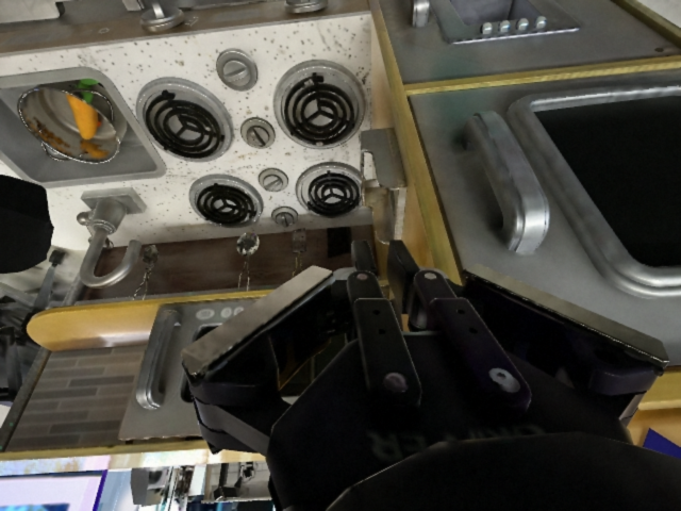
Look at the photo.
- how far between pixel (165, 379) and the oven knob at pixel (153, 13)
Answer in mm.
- About 465 mm
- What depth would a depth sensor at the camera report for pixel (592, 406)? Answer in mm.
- About 80 mm
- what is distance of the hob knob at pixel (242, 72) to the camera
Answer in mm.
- About 429 mm
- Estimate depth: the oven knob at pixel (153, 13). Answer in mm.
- About 434 mm
